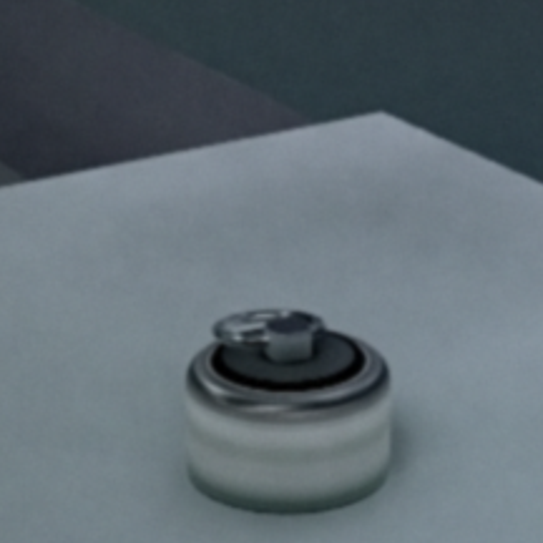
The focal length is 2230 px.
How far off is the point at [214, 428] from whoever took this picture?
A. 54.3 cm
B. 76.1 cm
A. 54.3 cm
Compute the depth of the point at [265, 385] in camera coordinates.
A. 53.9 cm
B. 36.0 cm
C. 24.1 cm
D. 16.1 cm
A. 53.9 cm
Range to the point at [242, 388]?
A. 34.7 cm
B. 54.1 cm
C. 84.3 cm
B. 54.1 cm
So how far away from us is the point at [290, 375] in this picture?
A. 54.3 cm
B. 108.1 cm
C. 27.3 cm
A. 54.3 cm
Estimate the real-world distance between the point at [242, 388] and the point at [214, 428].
1.2 cm
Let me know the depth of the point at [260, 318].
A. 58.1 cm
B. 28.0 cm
A. 58.1 cm
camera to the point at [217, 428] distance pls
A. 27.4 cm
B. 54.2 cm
B. 54.2 cm
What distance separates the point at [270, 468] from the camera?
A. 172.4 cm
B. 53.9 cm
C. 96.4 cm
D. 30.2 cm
B. 53.9 cm
